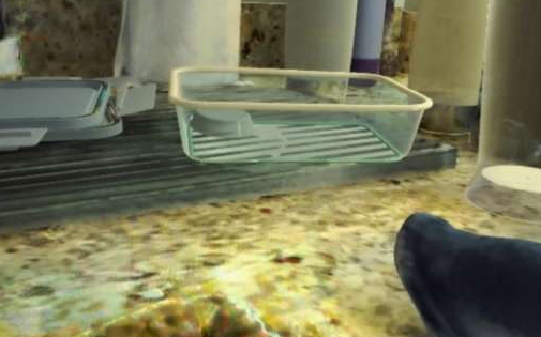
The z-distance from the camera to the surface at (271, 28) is ninety-nine centimetres.
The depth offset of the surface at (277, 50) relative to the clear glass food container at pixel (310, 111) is fifty-three centimetres.
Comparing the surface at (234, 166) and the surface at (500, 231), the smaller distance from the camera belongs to the surface at (500, 231).
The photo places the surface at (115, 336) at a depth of twenty-nine centimetres.
